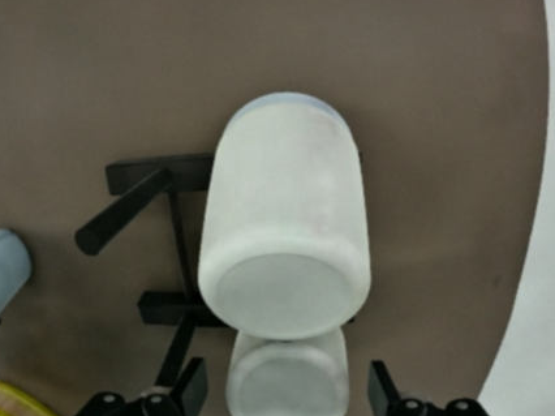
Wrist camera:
The dark cup rack at x=154, y=181 is at a depth of 18 centimeters.
Pixel x=306, y=46 is at a depth of 19 centimeters.
The white cup at x=283, y=235 is at a depth of 9 centimeters.
Pixel x=297, y=21 is at a depth of 19 centimeters.
